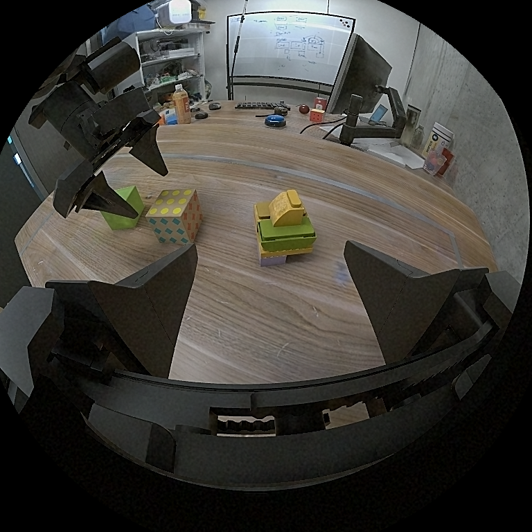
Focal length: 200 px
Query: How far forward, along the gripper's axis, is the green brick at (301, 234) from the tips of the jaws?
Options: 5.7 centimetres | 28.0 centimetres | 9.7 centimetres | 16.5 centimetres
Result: 9.7 centimetres
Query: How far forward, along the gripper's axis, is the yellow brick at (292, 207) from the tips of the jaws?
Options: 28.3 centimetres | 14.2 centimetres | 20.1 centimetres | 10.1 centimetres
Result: 10.1 centimetres
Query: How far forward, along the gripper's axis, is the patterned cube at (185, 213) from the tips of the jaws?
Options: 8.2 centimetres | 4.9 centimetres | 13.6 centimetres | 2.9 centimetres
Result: 13.6 centimetres
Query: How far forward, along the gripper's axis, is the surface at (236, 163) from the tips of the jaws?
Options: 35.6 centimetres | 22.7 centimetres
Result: 35.6 centimetres
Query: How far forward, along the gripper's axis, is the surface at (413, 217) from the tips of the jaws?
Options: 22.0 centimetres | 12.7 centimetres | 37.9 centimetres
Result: 22.0 centimetres
